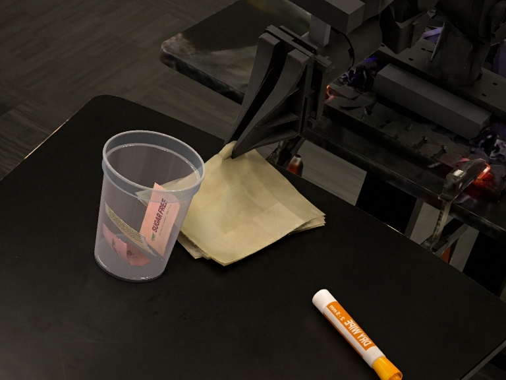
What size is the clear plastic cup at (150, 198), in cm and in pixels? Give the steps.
Physical span ≈ 13.6 cm
Edge pixels: (143, 282), (156, 132)
Span in pixels = √((156 - 143)² + (282 - 132)²) = 151 px
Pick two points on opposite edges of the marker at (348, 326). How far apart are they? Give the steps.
Physical span ≈ 1.7 cm
Edge pixels: (340, 334), (355, 321)
Span in pixels = √((355 - 340)² + (334 - 321)²) = 20 px
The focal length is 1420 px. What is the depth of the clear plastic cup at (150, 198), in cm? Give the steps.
Depth = focal length × physical span / span in pixels = 1420 × 13.6 / 151 = 127.9 cm
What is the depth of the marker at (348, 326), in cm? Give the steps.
Depth = focal length × physical span / span in pixels = 1420 × 1.7 / 20 = 120.7 cm
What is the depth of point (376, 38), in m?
1.472
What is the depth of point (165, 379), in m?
1.189
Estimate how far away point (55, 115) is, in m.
3.336
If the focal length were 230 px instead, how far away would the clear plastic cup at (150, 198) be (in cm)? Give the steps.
Depth = focal length × physical span / span in pixels = 230 × 13.6 / 151 = 20.7 cm
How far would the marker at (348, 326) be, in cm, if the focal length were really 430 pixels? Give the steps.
Depth = focal length × physical span / span in pixels = 430 × 1.7 / 20 = 36.5 cm
